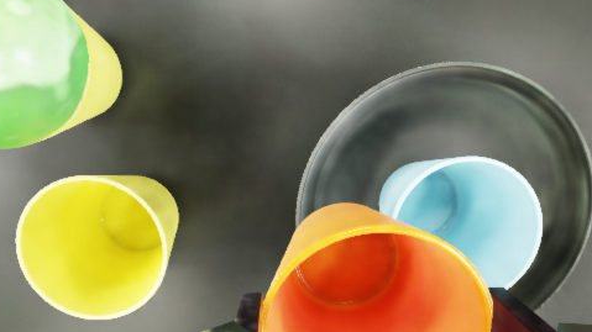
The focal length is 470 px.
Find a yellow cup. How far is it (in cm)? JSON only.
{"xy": [64, 244], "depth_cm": 27.9}
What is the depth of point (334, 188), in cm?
30.9
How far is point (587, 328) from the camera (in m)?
0.107
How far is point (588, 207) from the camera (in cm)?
26.8
